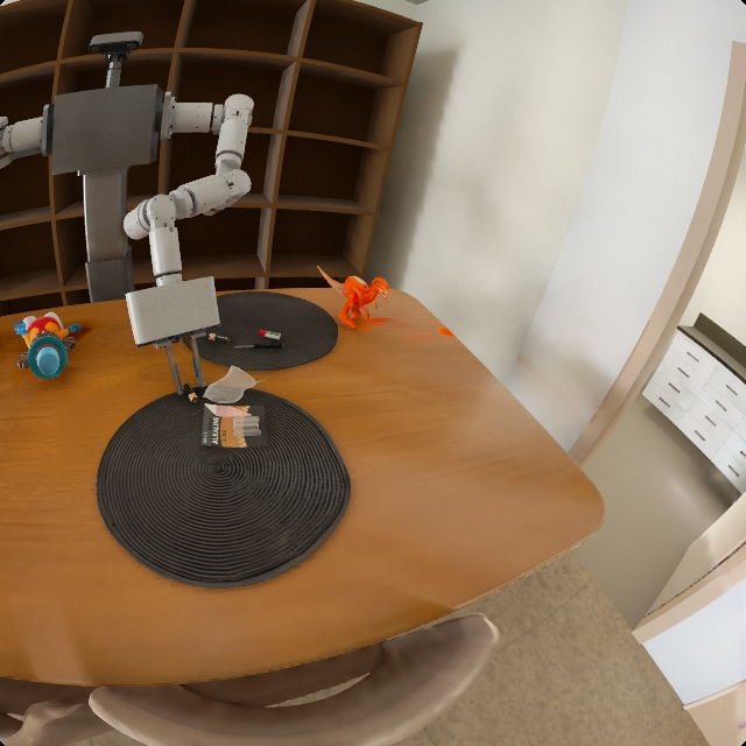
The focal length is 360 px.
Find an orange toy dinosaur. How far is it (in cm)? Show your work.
Pixel: (356, 289)
Edges: (345, 325), (354, 276)
Size in pixels = √((354 − 345)² + (325 − 276)²) = 50 px
Actual size ≈ 12.8 cm
Depth = focal length × actual size ÷ size in pixels = 360 × 12.8 ÷ 50 = 92.2 cm
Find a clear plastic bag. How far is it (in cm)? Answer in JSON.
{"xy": [216, 393], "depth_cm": 61.0}
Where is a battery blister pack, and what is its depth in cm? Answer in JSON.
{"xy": [247, 428], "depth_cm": 56.6}
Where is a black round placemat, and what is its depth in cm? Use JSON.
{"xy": [241, 534], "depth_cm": 41.9}
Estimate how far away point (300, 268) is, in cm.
206.9
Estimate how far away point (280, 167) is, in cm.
158.9
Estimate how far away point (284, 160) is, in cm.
186.3
